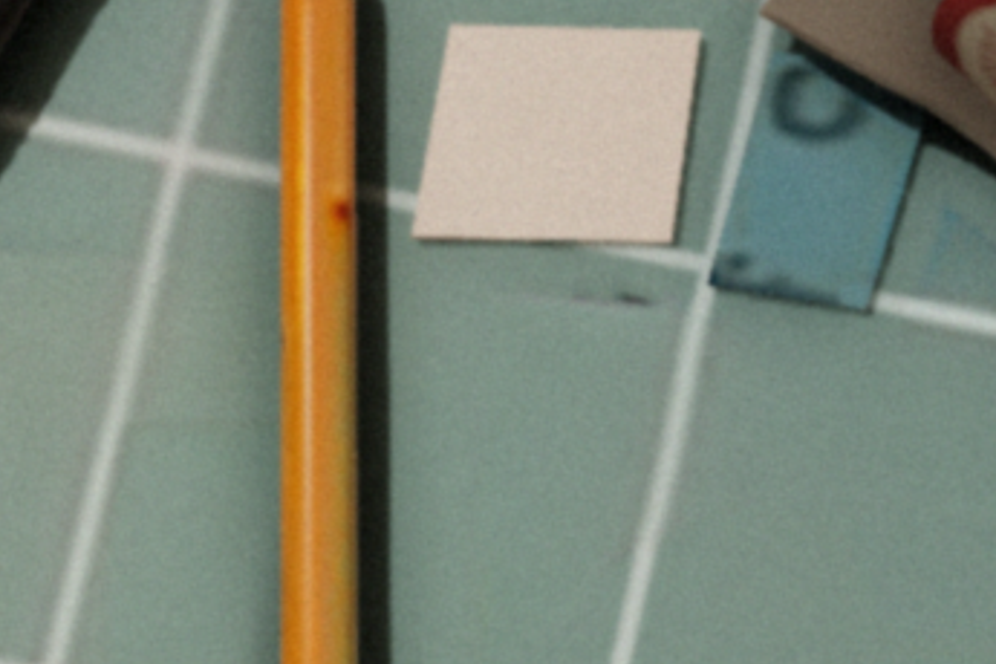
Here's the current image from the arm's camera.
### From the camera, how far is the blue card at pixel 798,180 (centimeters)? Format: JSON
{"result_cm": 16.3}

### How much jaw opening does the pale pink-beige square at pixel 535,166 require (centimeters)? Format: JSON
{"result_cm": 2.6}

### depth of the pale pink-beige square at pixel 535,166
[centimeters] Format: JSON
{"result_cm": 16.3}

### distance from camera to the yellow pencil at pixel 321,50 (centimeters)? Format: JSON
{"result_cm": 15.7}

